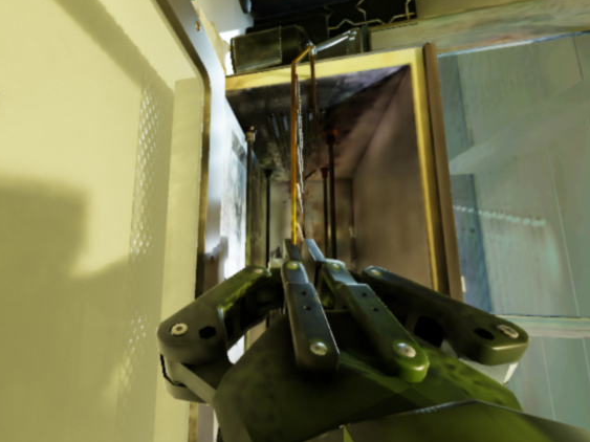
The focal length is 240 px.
(1) Pixel 436,259 — depth?
Solution: Approximately 19.1 centimeters
(2) does pixel 310,81 sit closer to the lens than pixel 322,331 does
Return a boolean.
Solution: False
(3) Estimate how far from the lens pixel 510,343 is.
Solution: Approximately 9.0 centimeters
(4) How far is pixel 381,370 from where the picture was taken?
Solution: Approximately 7.4 centimeters
(5) between pixel 337,240 and pixel 256,401 which is further from camera
Solution: Pixel 337,240
